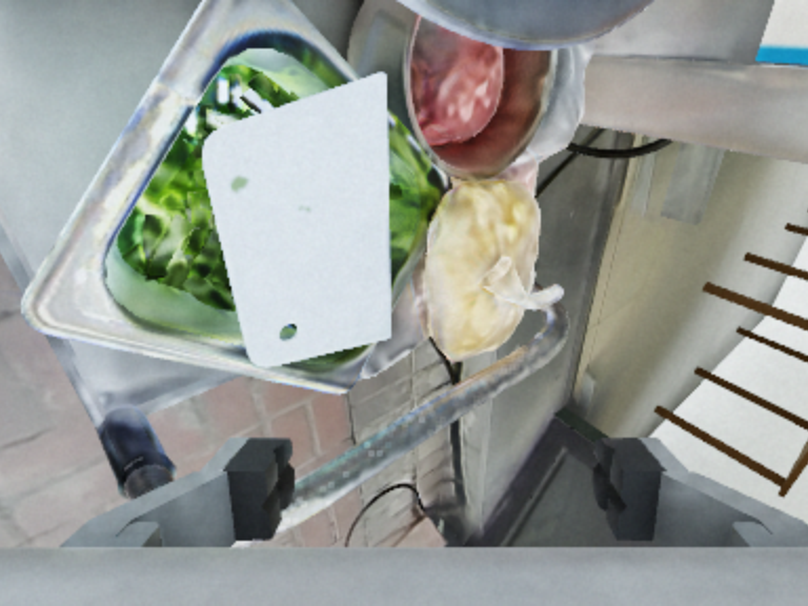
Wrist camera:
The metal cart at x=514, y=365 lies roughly 20.8 centimeters from the fingertips.
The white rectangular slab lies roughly 13.8 centimeters from the fingertips.
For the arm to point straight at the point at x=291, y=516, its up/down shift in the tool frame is 8.8 centimeters down.
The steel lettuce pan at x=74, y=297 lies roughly 14.8 centimeters from the fingertips.
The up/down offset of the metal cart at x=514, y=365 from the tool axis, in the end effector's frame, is 4.9 centimeters down.
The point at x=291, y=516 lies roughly 14.6 centimeters from the fingertips.
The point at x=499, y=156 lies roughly 22.0 centimeters from the fingertips.
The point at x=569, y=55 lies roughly 26.7 centimeters from the fingertips.
